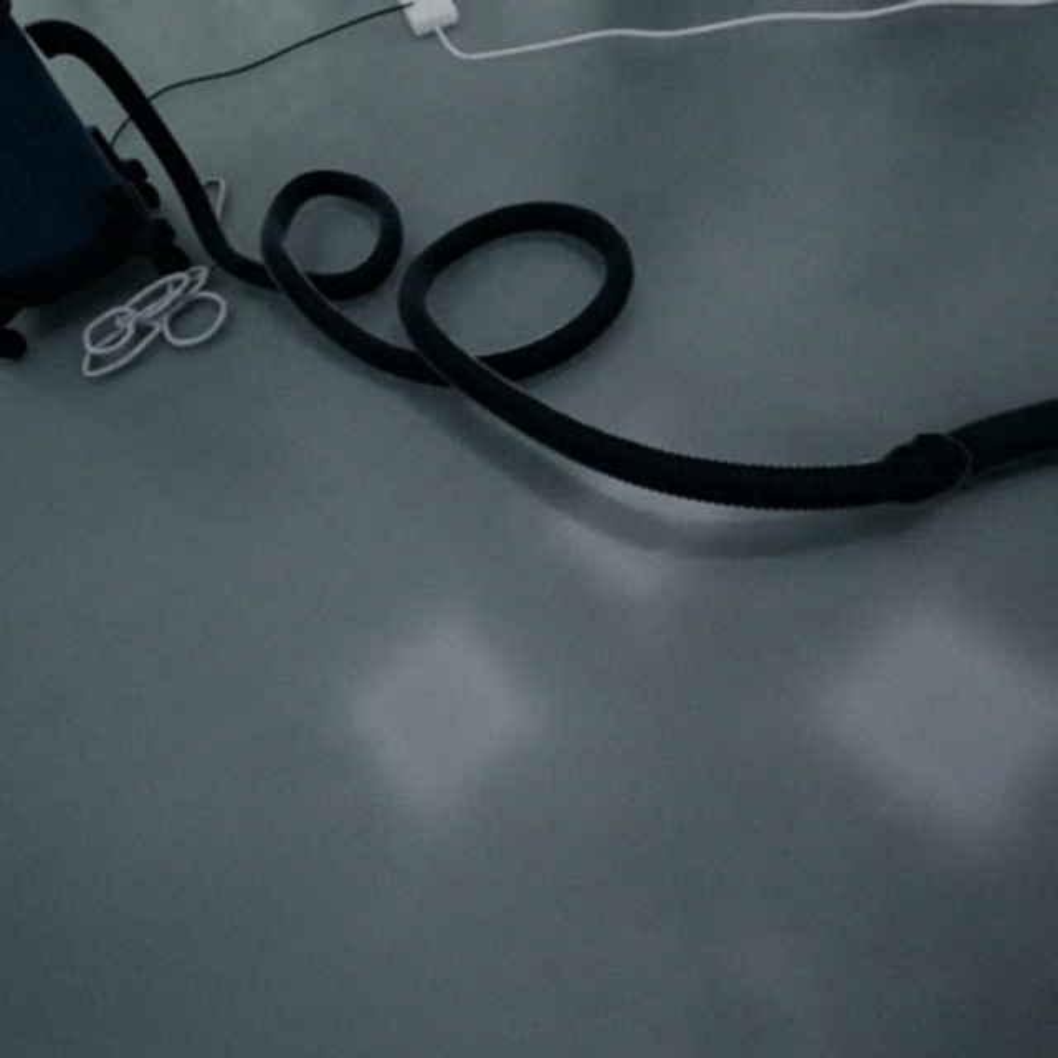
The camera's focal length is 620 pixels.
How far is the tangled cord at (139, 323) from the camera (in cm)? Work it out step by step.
True size ≈ 19.9 cm
Edges: (84, 342), (220, 297)
Size in the image = √((220 − 84)² + (342 − 297)²) = 143 px
Depth = focal length × true size / size in the image = 620 × 19.9 / 143 = 86.3 cm
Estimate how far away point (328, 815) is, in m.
0.487
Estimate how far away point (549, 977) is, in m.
0.404
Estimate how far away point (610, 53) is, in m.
1.115
